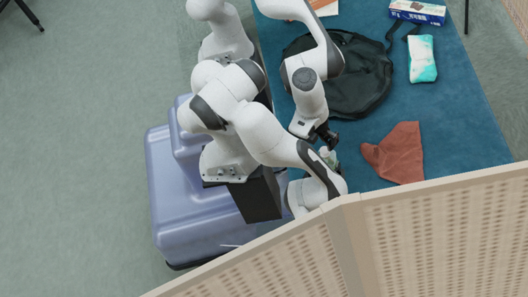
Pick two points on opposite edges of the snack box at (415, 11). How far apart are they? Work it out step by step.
Physical span ≈ 21.1 cm
Opposite edges: (388, 7), (445, 16)
Apparent span = √((445 - 388)² + (16 - 7)²) = 58 px
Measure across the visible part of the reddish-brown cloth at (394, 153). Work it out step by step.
Physical span ≈ 18.7 cm
Opposite edges: (365, 158), (422, 150)
Apparent span = √((422 - 365)² + (158 - 150)²) = 58 px
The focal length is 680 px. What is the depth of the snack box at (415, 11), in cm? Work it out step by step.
Depth = focal length × physical span / apparent span = 680 × 21.1 / 58 = 247.4 cm
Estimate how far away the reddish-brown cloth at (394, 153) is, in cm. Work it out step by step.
Depth = focal length × physical span / apparent span = 680 × 18.7 / 58 = 219.2 cm
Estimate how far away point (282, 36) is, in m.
2.659
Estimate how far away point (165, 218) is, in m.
2.751
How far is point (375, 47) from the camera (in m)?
2.508
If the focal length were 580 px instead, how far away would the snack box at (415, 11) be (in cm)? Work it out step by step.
Depth = focal length × physical span / apparent span = 580 × 21.1 / 58 = 211.0 cm
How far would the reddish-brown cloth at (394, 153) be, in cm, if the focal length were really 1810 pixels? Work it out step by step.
Depth = focal length × physical span / apparent span = 1810 × 18.7 / 58 = 583.6 cm
